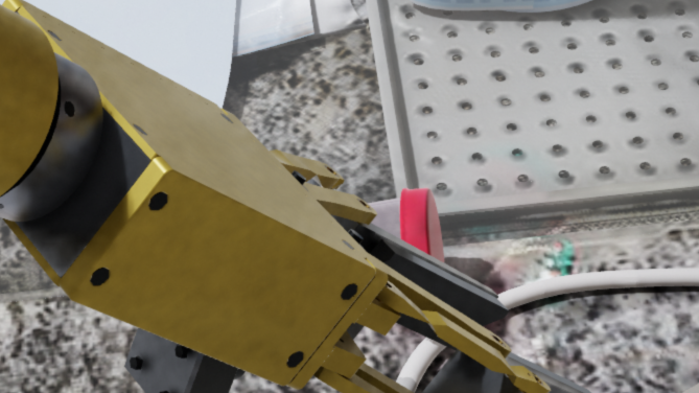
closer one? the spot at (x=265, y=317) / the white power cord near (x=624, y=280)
the spot at (x=265, y=317)
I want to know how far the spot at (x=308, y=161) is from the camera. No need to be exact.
72cm
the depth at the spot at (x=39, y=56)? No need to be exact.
55cm
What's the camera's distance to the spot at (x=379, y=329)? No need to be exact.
64cm
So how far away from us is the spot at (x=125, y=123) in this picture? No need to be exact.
57cm
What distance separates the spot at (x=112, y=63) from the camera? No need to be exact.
62cm
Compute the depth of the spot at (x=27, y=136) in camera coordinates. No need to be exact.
55cm
